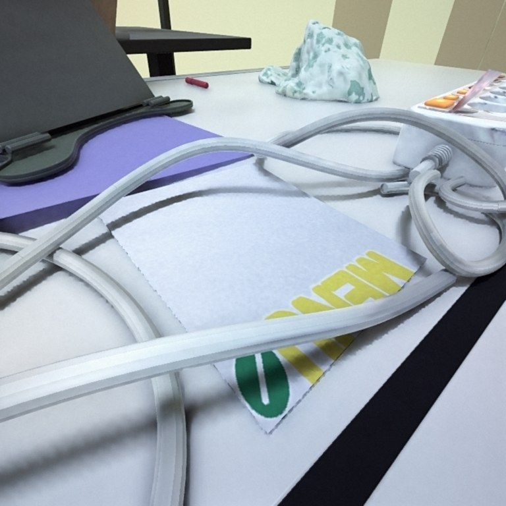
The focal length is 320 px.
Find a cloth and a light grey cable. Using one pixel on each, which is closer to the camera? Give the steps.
Cloth: at (324, 51), depth ≈ 44.6 cm
Light grey cable: at (345, 124), depth ≈ 18.9 cm
Comparison: 18.9 < 44.6
Closer: light grey cable
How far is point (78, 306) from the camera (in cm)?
12.9
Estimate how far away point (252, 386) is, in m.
0.100
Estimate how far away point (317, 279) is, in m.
0.142
